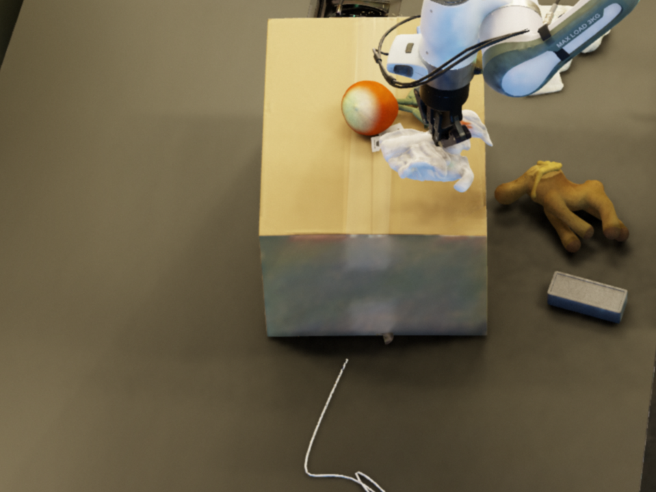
Distance, the white cable near column 305, row 465 to the spot at pixel column 449, row 465? 0.7 ft
Say the depth of the spot at pixel column 312, row 3. 15.6 ft
Distance of the grey block near column 564, row 289 relative to the brown plush toy near column 562, row 199? 0.6 ft
Looking at this photo, what's the depth of the grey block near column 564, row 289? 14.1 ft
What's the depth to the brown plush toy near column 562, row 199? 14.4 ft
How much distance separates the camera from the white cable near column 305, row 465? 13.6 ft
